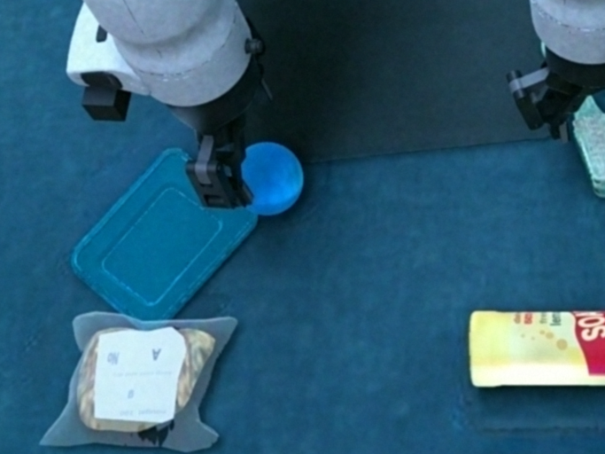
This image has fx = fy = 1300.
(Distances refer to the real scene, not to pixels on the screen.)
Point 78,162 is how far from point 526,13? around 43.4 cm
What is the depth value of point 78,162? around 121.4 cm
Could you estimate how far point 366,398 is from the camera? around 106.4 cm
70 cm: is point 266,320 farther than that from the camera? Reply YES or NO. YES
